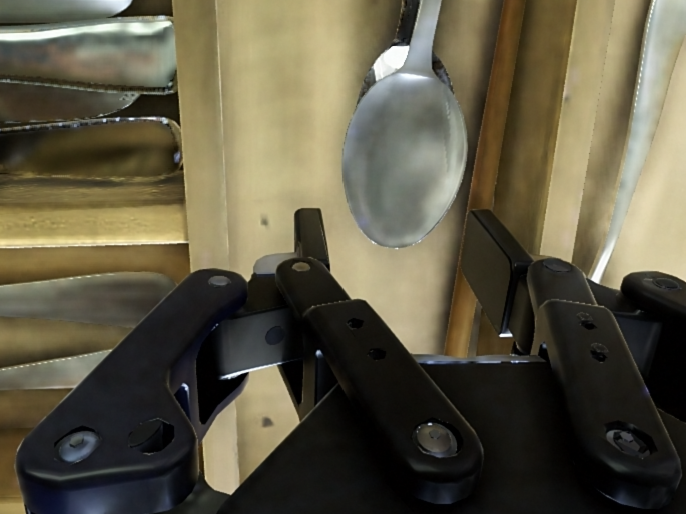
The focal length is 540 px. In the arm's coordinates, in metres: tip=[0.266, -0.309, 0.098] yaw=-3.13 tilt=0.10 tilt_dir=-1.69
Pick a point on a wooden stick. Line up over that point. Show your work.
Wooden stick: pixel (491, 110)
Going straight down, the gripper lands at: (383, 222)
Error right in the picture ≈ 0.029 m
Error up in the picture ≈ 0.039 m
Picture right, in the arm's axes = (cos(yaw), sin(yaw)) = (cos(-3.13), sin(-3.13)) = (-1.000, -0.012)
Picture up, in the arm's axes = (-sin(yaw), cos(yaw)) = (0.012, -1.000)
Move = error right × picture right + error up × picture up = 0.029 × (-1.000, -0.012) + 0.039 × (0.012, -1.000) = (-0.029, -0.039) m
Goal = tip + move = (0.266, -0.309) + (-0.029, -0.039) = (0.237, -0.348) m
Distance to move = √((-0.029)² + (-0.039)²) = 0.049 m
Lined up before the move (within 0.02 m)? 0.049 ≥ 0.02, so no
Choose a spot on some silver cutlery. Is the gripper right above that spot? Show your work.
Silver cutlery: pixel (139, 42)
Going straight down, the gripper lands at: (383, 222)
Error right in the picture ≈ -0.074 m
Error up in the picture ≈ 0.056 m
Picture right, in the arm's axes = (cos(yaw), sin(yaw)) = (cos(-3.13), sin(-3.13)) = (-1.000, -0.012)
Picture up, in the arm's axes = (-sin(yaw), cos(yaw)) = (0.012, -1.000)
Move = error right × picture right + error up × picture up = -0.074 × (-1.000, -0.012) + 0.056 × (0.012, -1.000) = (0.075, -0.055) m
Goal = tip + move = (0.266, -0.309) + (0.075, -0.055) = (0.341, -0.364) m
Distance to move = √(0.075² + (-0.055)²) = 0.093 m
Lined up (within 0.02 m)? 0.093 ≥ 0.02, so no
